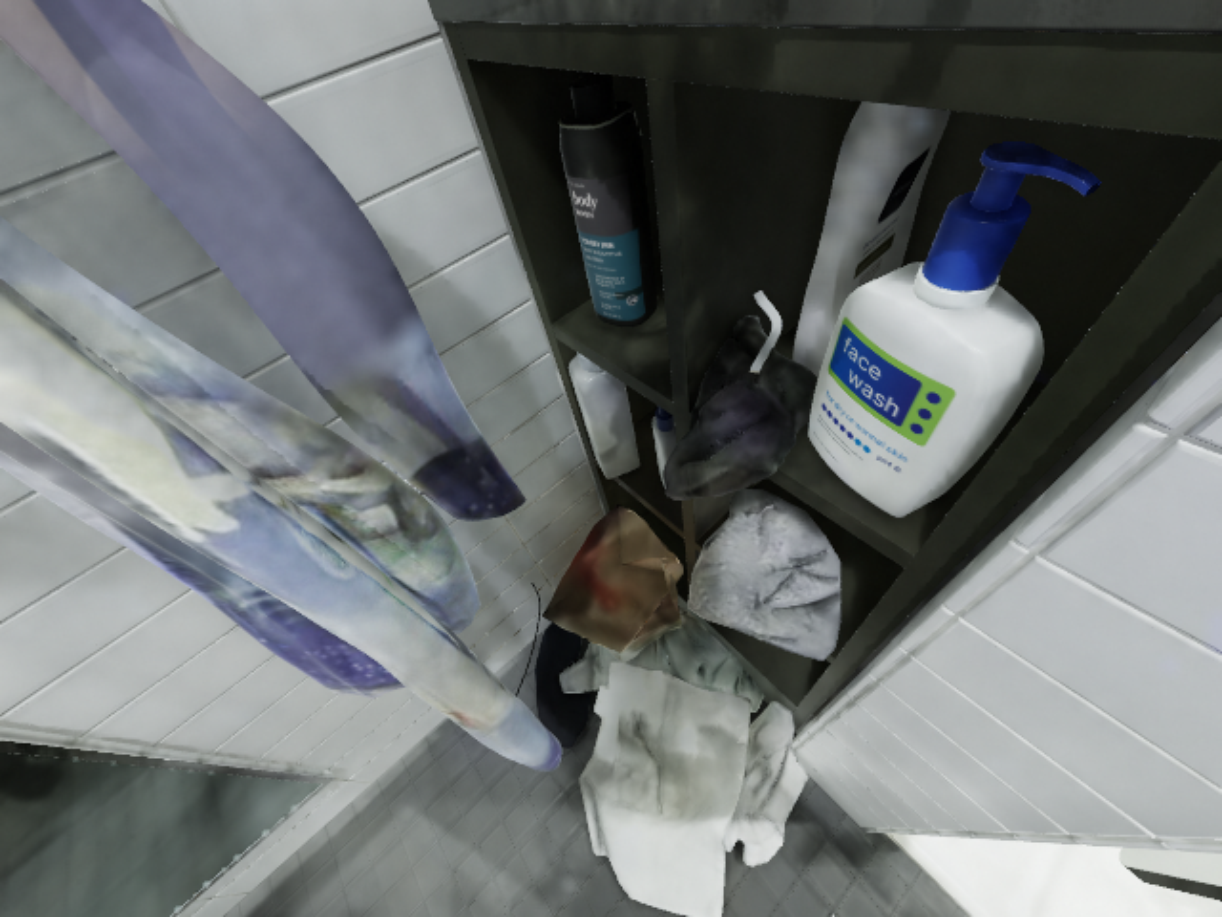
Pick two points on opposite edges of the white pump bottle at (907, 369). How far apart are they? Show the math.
True size ≈ 10.3 cm
Endpoints: (838, 318), (996, 436)
Apparent size = sqrt((996 - 838)^2 + (436 - 318)^2) = 197 px
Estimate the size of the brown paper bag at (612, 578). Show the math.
True size ≈ 20.3 cm
Endpoints: (574, 556), (681, 618)
Apparent size = sqrt((681 - 574)^2 + (618 - 556)^2) = 124 px
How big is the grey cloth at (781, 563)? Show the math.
True size ≈ 14.8 cm
Endpoints: (752, 637), (802, 510)
Apparent size = sqrt((802 - 752)^2 + (637 - 510)^2) = 136 px
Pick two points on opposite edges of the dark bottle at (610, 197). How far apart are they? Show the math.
True size ≈ 6.4 cm
Endpoints: (572, 202), (647, 194)
Apparent size = sqrt((647 - 572)^2 + (202 - 194)^2) = 75 px
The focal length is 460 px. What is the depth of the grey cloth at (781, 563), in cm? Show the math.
Distance = focal length * true size / apparent size = 460 * 14.8 / 136 = 50.1 cm
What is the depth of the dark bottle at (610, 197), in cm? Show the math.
Distance = focal length * true size / apparent size = 460 * 6.4 / 75 = 39.3 cm
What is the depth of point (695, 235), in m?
0.287
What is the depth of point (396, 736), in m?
0.813
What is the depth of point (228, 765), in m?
0.573
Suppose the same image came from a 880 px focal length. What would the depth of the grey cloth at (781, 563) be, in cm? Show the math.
Distance = focal length * true size / apparent size = 880 * 14.8 / 136 = 95.8 cm
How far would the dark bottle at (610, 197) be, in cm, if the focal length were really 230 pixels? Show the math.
Distance = focal length * true size / apparent size = 230 * 6.4 / 75 = 19.6 cm
